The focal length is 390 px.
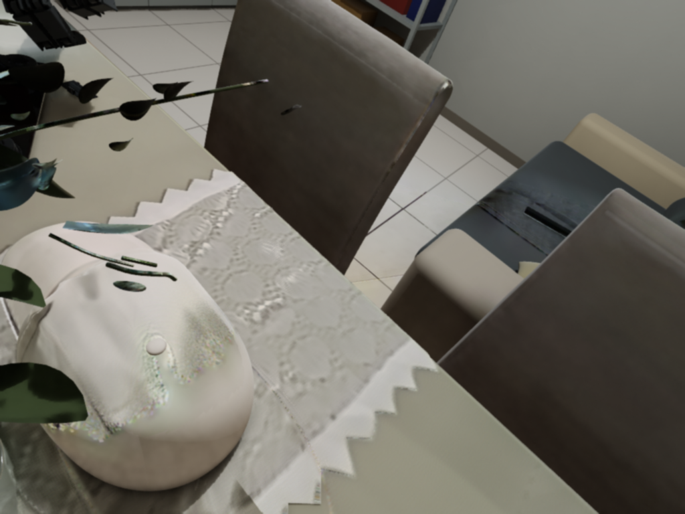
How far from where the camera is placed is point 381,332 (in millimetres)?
497

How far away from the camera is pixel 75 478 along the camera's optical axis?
0.313 m

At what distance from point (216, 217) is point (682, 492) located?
2.490ft

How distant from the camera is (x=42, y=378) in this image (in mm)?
176

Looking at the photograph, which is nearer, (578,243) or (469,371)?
(578,243)

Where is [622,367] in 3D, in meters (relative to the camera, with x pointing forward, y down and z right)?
(0.548, 0.156, 0.395)

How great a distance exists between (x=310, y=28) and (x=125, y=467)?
66.2cm

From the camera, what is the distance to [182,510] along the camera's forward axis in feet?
1.052

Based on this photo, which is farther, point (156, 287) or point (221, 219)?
point (221, 219)

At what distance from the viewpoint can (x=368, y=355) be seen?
47.0 cm

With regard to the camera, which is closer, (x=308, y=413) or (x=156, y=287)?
(x=156, y=287)

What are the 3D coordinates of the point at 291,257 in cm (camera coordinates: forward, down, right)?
(53.2, 0.0, -7.0)

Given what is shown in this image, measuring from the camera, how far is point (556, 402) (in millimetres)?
614

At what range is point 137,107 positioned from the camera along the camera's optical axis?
5.19 inches

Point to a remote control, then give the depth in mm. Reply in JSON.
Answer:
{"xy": [540, 219], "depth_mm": 1566}

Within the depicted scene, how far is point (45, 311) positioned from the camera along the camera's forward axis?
0.290 m

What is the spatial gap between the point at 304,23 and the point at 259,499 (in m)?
0.687

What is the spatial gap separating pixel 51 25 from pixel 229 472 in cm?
56.5
